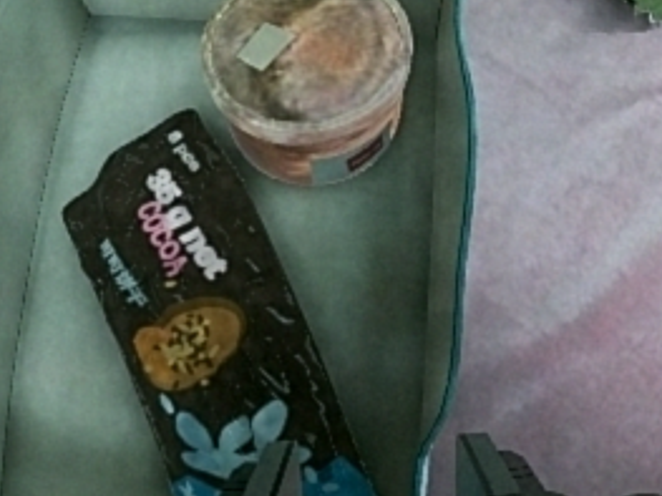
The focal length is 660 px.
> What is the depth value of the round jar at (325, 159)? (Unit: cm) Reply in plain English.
Depth: 28.0 cm.
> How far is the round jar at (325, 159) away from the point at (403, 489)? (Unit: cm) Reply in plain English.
Approximately 14.3 cm.
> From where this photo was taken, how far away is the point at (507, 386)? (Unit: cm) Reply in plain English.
The camera is 28.0 cm from the point at (507, 386).
